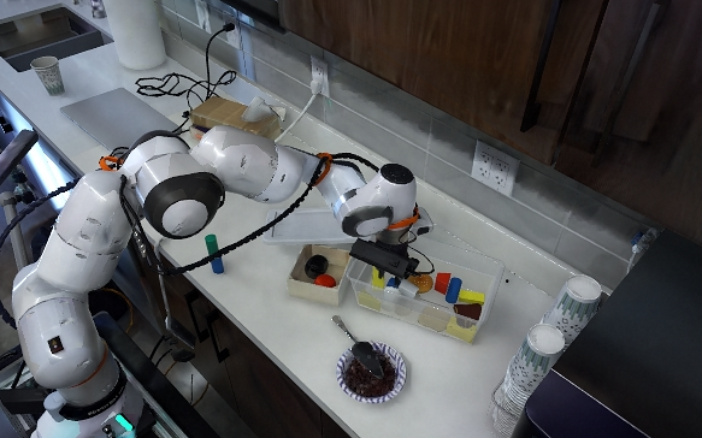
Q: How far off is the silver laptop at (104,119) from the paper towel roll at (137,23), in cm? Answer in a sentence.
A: The vector from the paper towel roll at (137,23) to the silver laptop at (104,119) has a length of 43 cm.
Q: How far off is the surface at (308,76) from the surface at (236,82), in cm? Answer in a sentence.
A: The vector from the surface at (236,82) to the surface at (308,76) has a length of 42 cm.
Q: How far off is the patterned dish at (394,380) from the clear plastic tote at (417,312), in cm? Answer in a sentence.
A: The vector from the clear plastic tote at (417,312) to the patterned dish at (394,380) has a length of 16 cm.
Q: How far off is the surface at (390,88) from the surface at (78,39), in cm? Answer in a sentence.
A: The vector from the surface at (78,39) to the surface at (390,88) has a length of 174 cm.
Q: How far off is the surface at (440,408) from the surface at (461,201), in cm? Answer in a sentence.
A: The vector from the surface at (461,201) to the surface at (440,408) has a length of 55 cm.
